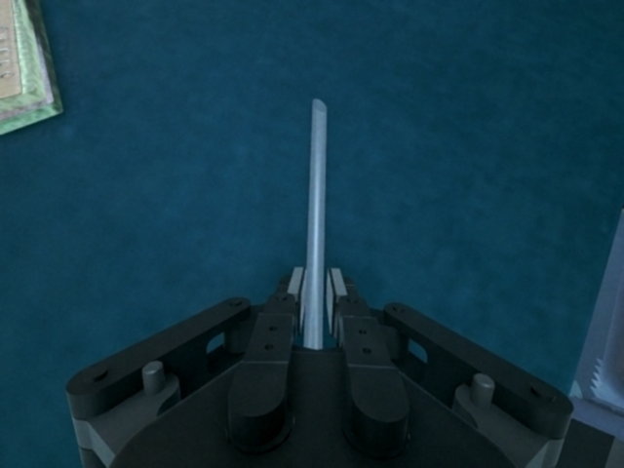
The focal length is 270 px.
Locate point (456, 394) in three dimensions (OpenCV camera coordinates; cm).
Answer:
(4.2, 4.6, 7.7)

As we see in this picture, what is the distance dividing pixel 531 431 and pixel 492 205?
0.149 m

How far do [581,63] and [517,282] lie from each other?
0.633 feet

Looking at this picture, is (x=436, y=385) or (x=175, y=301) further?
(x=175, y=301)

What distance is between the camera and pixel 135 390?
0.073 m

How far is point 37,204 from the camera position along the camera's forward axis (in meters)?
0.181

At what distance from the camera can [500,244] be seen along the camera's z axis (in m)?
0.173

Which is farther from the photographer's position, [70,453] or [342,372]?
[70,453]

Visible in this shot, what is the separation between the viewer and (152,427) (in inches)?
2.27

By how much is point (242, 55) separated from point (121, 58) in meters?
0.097

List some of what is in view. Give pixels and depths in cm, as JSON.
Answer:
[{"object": "straw", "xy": [312, 315], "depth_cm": 15.1}, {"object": "notebook", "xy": [9, 125], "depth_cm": 19.2}]

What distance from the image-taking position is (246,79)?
20.8 cm

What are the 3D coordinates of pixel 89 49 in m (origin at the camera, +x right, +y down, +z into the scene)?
(-0.182, -0.151, 0.217)

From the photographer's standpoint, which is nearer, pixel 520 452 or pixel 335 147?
pixel 520 452

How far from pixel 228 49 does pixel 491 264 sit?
0.834 ft

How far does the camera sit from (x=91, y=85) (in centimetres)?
20.7

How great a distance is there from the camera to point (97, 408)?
0.066 metres

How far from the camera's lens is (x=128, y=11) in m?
0.228
